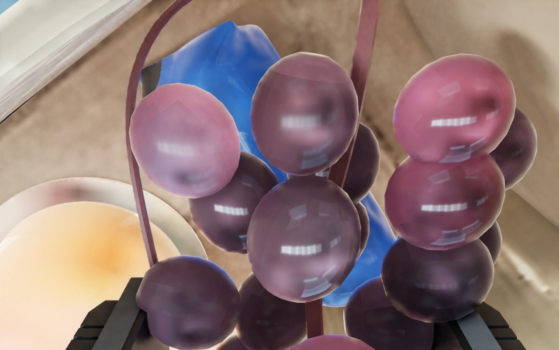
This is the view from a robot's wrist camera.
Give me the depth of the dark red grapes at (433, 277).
10.9 cm.

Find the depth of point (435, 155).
10.1 cm.

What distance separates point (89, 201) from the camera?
21.1 cm.

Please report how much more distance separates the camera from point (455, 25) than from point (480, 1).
3.1 cm.

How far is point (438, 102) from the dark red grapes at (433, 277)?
3.1 cm.

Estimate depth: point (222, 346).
14.0 cm.

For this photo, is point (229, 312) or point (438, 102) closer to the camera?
Point (438, 102).

